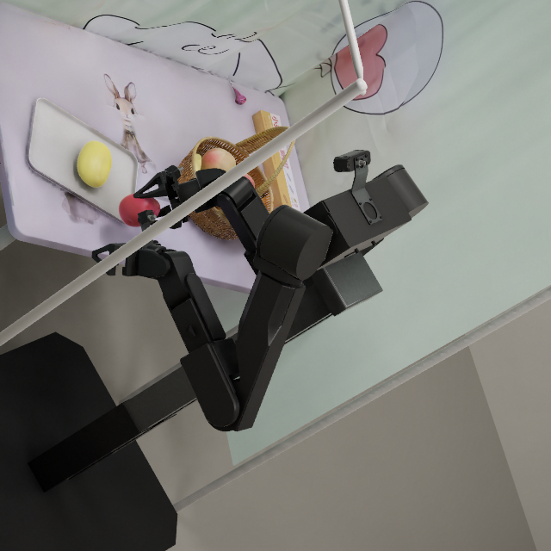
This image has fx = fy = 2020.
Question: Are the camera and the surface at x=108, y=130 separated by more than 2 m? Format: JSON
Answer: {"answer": true}

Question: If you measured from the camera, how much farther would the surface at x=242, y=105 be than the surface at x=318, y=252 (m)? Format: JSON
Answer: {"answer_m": 1.1}

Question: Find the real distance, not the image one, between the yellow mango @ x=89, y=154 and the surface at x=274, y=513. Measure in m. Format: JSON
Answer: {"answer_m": 1.5}

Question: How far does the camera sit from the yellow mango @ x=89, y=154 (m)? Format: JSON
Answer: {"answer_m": 4.5}

